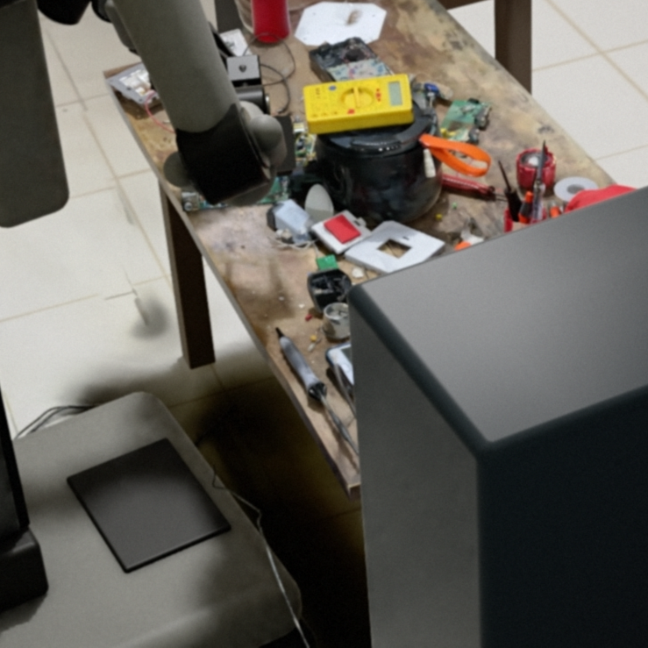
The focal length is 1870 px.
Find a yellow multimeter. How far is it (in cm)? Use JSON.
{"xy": [347, 96], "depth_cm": 233.9}
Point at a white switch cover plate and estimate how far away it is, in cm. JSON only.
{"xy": [375, 259], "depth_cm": 227.0}
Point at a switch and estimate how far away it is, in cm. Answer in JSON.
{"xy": [348, 229], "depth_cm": 230.7}
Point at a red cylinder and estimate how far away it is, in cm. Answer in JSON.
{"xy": [262, 7], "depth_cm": 270.4}
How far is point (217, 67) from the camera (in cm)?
172.5
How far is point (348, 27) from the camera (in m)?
2.75
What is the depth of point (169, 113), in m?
1.73
